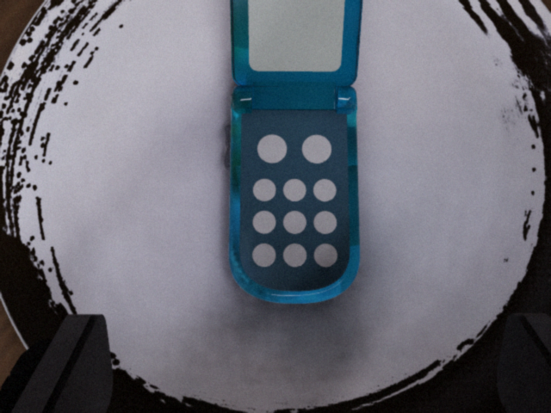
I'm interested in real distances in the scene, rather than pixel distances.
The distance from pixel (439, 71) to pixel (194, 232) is 0.13 metres.
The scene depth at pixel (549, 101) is 0.26 metres.
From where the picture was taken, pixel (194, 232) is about 0.26 metres away.
